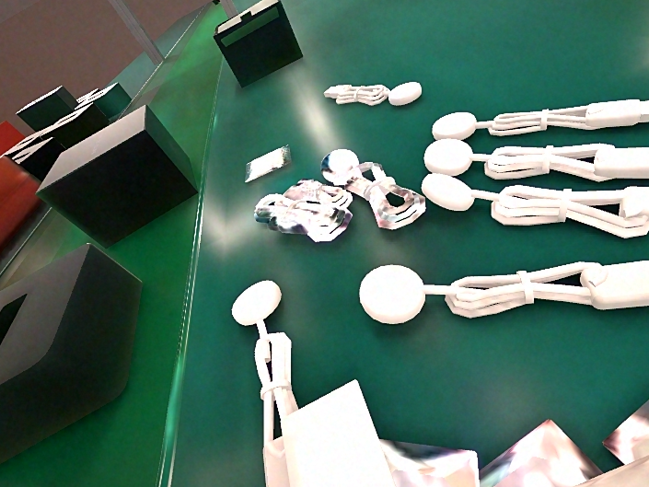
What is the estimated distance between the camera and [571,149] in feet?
0.512

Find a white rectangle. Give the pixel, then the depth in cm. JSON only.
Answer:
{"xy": [332, 445], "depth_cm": 10.2}

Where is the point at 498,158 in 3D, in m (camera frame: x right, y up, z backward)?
(0.093, 0.045, -0.170)

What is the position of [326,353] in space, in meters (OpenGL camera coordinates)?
(0.001, -0.050, -0.145)

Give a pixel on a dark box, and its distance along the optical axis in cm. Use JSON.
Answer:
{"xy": [278, 53], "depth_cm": 48.6}

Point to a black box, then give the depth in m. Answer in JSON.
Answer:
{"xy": [103, 179], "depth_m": 0.305}

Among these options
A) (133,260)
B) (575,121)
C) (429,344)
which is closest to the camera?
(429,344)

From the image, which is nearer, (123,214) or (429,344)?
(429,344)

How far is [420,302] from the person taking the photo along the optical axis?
12.8cm

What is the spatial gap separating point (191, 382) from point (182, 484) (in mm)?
44

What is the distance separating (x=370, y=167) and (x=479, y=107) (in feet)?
0.307

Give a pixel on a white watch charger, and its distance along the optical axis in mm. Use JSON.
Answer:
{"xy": [632, 214], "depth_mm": 123}

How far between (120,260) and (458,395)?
12.40 inches

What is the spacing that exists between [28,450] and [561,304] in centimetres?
29.2

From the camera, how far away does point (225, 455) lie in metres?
0.132

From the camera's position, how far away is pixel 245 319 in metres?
0.163

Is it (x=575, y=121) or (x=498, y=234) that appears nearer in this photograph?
(x=498, y=234)

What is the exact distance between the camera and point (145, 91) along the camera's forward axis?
3.090 feet

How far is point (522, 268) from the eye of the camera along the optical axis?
0.135 m

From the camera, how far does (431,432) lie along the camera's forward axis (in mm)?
109

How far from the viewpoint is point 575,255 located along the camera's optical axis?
13.0cm
